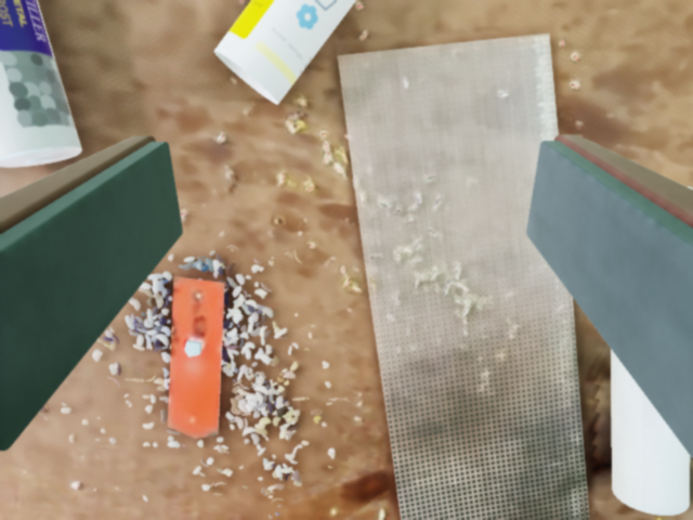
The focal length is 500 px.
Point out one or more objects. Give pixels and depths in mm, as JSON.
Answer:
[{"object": "flat orange strip", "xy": [187, 390], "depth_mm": 342}, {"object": "sealant tube", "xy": [283, 43], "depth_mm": 284}]

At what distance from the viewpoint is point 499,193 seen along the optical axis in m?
0.35

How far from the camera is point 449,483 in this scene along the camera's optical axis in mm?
370

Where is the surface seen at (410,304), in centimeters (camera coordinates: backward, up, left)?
(-35.1, -3.1, -4.5)

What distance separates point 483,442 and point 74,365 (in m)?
0.35

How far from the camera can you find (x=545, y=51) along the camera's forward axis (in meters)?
0.34

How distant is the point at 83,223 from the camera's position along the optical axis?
0.07 metres

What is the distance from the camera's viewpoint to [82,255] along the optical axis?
0.07 metres

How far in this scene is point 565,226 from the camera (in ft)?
0.27

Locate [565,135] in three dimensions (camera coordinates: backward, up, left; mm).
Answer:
(-94, 23, -41)

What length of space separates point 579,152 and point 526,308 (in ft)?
0.95

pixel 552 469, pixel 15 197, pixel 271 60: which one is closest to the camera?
pixel 15 197

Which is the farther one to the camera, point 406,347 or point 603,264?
point 406,347

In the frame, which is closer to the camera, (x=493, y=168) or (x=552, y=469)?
(x=493, y=168)

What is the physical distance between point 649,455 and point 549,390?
0.234ft

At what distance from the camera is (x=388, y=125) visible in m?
0.34

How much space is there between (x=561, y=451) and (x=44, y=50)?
1.417ft

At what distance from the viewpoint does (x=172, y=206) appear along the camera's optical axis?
0.10m
